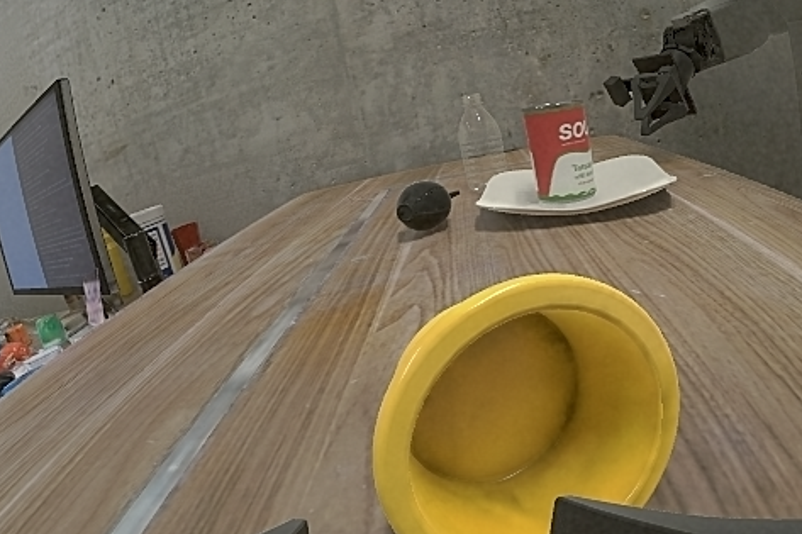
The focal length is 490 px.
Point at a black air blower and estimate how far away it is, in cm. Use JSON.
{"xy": [419, 199], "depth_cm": 48.1}
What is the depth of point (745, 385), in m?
0.162
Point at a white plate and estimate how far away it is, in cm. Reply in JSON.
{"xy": [636, 175], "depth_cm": 50.6}
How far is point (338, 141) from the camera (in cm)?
109.2
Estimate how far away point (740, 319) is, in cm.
20.6
